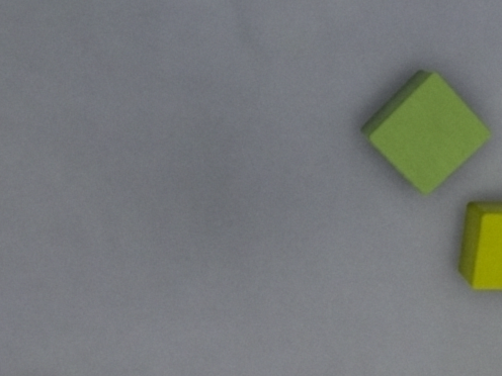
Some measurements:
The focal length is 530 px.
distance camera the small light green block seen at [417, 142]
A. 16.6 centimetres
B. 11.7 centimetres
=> A. 16.6 centimetres
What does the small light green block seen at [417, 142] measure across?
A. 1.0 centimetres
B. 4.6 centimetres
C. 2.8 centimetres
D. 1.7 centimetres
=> C. 2.8 centimetres
